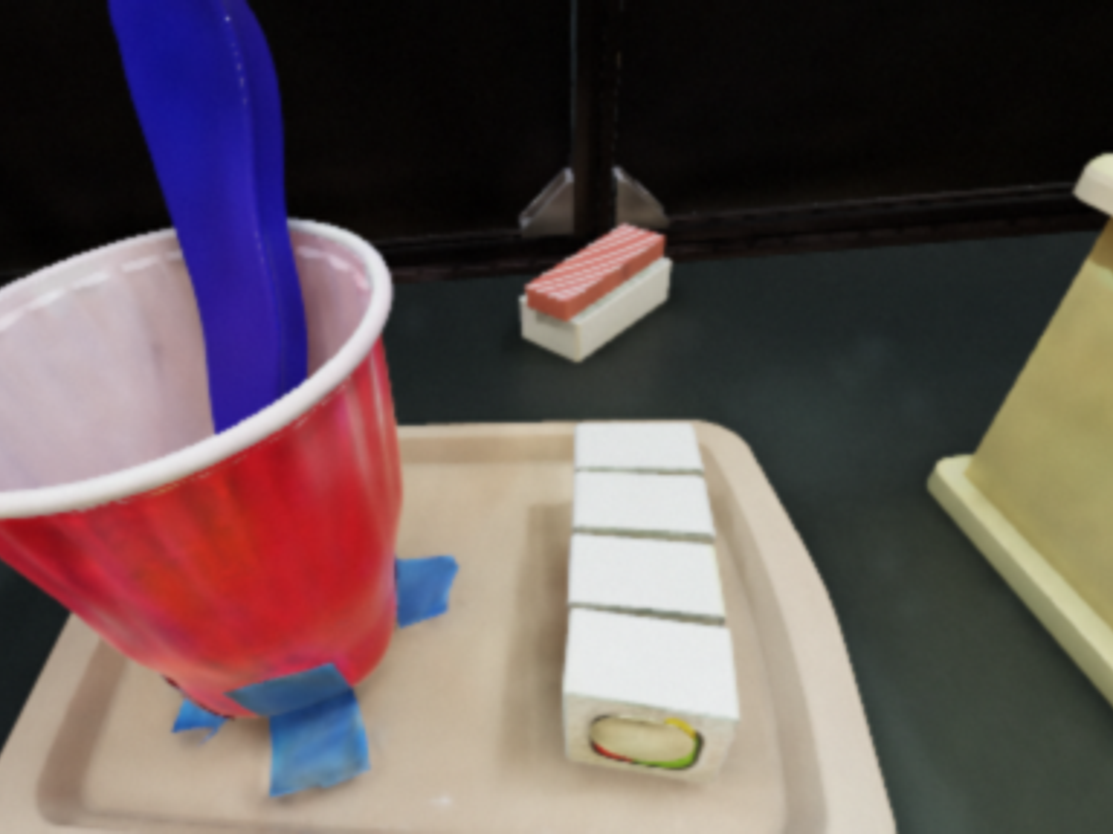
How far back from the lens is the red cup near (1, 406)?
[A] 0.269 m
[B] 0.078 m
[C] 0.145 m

[C]

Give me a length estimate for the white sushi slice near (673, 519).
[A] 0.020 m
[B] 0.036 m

[B]

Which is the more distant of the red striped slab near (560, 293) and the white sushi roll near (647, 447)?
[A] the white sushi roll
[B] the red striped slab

[B]

